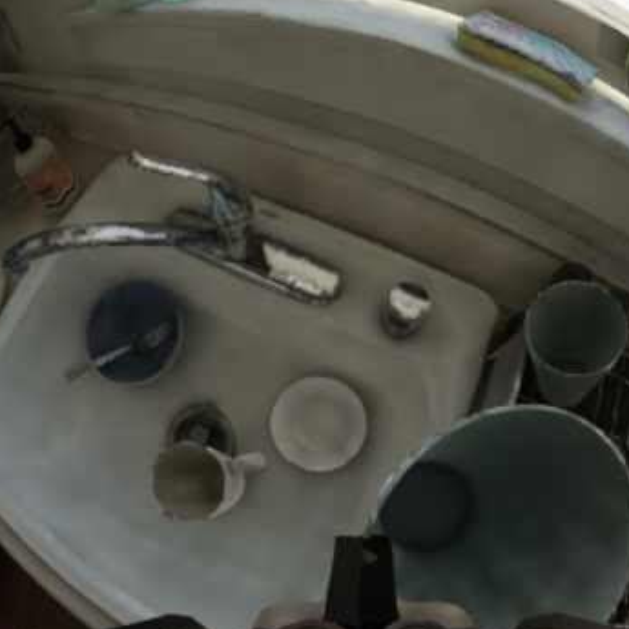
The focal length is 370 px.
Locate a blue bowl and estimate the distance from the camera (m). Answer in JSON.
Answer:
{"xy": [148, 303], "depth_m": 0.617}

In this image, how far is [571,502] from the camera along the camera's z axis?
0.104 m

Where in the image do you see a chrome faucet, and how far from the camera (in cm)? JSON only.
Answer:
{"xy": [179, 232], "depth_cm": 36.6}

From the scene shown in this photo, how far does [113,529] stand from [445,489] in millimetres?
489

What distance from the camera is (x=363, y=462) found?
1.681ft

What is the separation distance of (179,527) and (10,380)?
34.1 centimetres

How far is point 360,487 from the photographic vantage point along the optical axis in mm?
488

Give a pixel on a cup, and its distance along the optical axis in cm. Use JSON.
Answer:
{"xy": [560, 354], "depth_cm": 33.8}

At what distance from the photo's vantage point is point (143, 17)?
28.7 cm

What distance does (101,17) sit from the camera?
0.299 meters

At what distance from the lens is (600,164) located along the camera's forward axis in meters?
0.238

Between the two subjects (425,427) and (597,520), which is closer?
(597,520)

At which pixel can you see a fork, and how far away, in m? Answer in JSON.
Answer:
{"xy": [143, 343], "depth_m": 0.589}

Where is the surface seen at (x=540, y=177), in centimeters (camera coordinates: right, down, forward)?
(20.9, -12.9, 28.9)

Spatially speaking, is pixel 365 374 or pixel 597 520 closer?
pixel 597 520

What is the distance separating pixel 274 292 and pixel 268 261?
36 mm

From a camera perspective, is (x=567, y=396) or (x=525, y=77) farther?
(x=567, y=396)

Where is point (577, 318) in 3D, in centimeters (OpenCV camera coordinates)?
(24.4, 0.5, 28.9)

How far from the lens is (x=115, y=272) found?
582mm

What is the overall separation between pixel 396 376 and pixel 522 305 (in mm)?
186

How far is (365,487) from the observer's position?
47.6 cm

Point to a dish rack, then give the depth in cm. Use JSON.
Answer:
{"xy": [611, 405], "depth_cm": 35.0}
